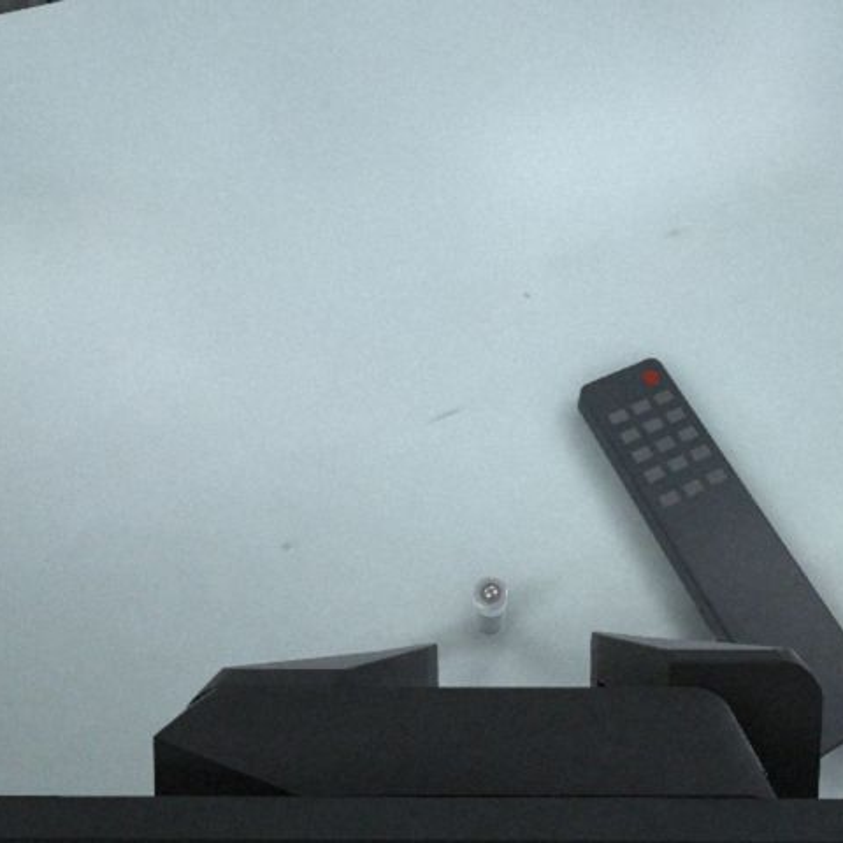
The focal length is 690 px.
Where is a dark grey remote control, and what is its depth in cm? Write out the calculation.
Pixel: (771, 610)
Edges: (683, 586), (772, 525)
Apparent size = √((772 − 683)² + (586 − 525)²) = 108 px
Actual size ≈ 4.0 cm
Distance = focal length × actual size ÷ apparent size = 690 × 4.0 ÷ 108 = 25.6 cm
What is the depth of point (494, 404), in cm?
28.6
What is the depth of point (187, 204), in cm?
32.6
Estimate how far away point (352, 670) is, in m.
0.097
